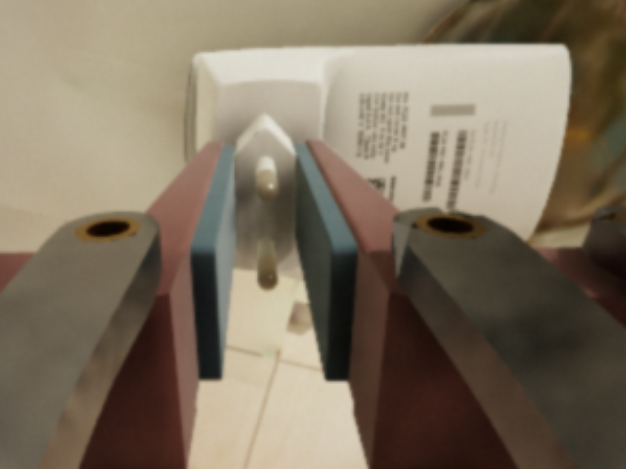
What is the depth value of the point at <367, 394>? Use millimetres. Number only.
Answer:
50
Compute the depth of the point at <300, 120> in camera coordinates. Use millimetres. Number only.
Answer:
110
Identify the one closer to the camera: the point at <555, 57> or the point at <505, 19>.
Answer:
point at <555, 57>
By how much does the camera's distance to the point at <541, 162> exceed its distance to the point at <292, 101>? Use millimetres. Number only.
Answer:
35
